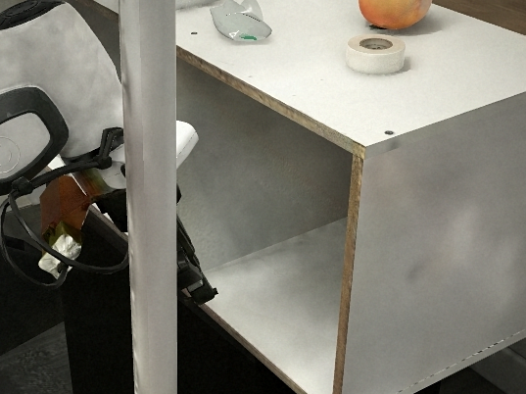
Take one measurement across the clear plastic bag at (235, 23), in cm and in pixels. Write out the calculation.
True span ~ 4.7 cm
Opposite edges: (219, 31), (261, 12)
Span in pixels = sqrt((261 - 219)**2 + (31 - 12)**2) = 46 px
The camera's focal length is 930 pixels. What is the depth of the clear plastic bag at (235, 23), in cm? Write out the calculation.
Depth = focal length * true span / span in pixels = 930 * 4.7 / 46 = 95.0 cm
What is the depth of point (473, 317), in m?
0.955
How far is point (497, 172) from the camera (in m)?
0.857
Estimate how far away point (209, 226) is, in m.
1.111
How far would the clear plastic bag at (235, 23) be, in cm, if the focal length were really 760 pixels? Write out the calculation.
Depth = focal length * true span / span in pixels = 760 * 4.7 / 46 = 77.7 cm
